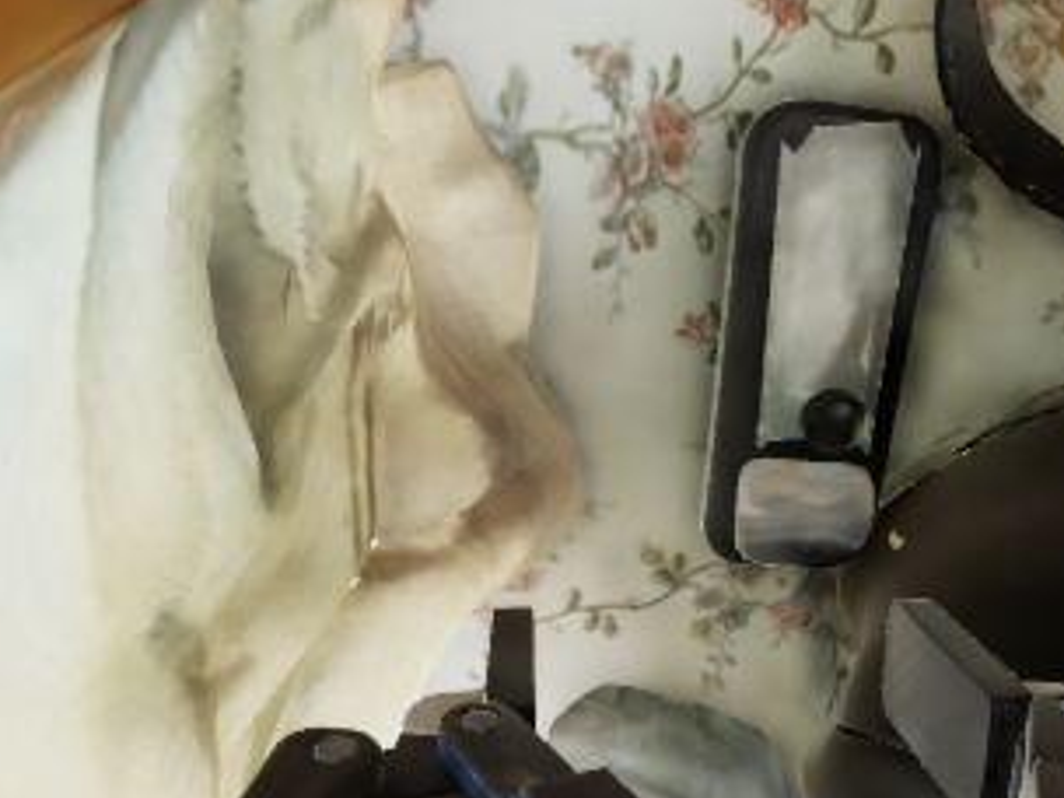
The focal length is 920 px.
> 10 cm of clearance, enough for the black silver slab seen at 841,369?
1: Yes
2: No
1
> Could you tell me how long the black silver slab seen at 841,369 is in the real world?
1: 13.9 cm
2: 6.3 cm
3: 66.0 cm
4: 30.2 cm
1
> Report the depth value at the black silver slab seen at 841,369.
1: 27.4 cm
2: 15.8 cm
1
